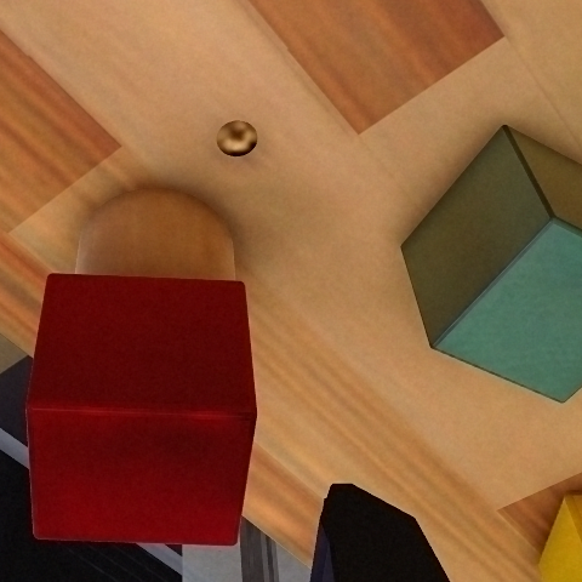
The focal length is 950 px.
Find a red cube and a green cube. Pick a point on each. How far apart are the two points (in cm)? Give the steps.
Red cube: pixel (178, 401), depth ≈ 12.5 cm
Green cube: pixel (536, 298), depth ≈ 15.0 cm
Gap in the image plane ≈ 5.8 cm
Depth gap = 15.0 - 12.5 = 2.5 cm
Total distance = √(gap in the image plane² + depth gap²) = √(5.8² + 2.5²) = 6.3 cm
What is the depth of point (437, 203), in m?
0.172
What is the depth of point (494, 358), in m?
0.158
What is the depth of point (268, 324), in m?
0.192
